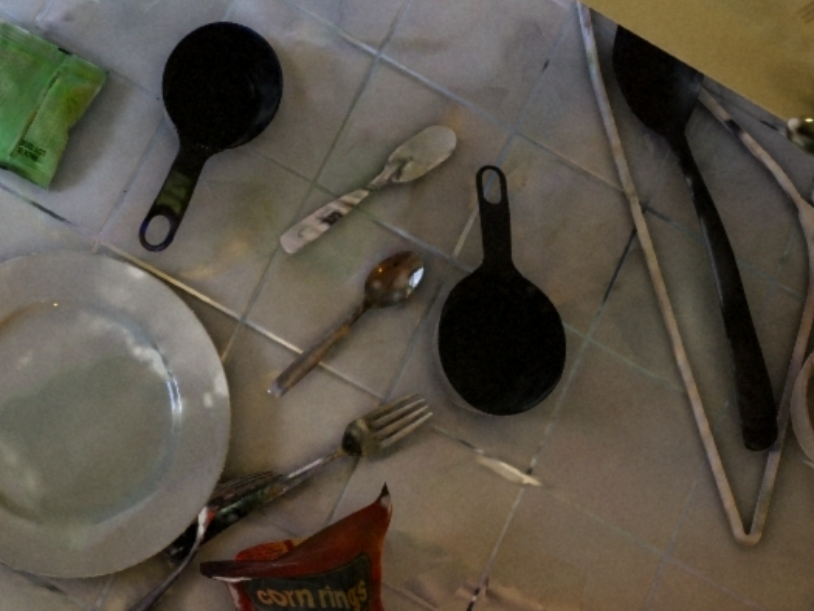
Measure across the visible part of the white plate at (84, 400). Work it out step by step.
True span ≈ 21.1 cm
Opposite edges: (68, 250), (68, 578)
Apparent span = 578 − 250 = 328 px
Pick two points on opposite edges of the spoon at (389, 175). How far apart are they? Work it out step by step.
True span ≈ 15.3 cm
Opposite edges: (282, 246), (454, 132)
Apparent span = √((454 − 282)² + (246 − 132)²) = 206 px
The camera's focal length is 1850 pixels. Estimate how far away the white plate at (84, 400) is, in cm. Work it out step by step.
Distance from the camera = focal length × true span / apparent span = 1850 × 21.1 / 328 = 119.0 cm
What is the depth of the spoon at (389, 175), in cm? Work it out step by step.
Distance from the camera = focal length × true span / apparent span = 1850 × 15.3 / 206 = 137.4 cm
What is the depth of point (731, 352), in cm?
130.0
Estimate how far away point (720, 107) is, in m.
1.377
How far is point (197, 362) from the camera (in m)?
1.224
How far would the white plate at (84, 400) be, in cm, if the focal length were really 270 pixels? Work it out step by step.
Distance from the camera = focal length × true span / apparent span = 270 × 21.1 / 328 = 17.4 cm
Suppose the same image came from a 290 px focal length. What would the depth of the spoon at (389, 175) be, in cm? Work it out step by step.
Distance from the camera = focal length × true span / apparent span = 290 × 15.3 / 206 = 21.5 cm
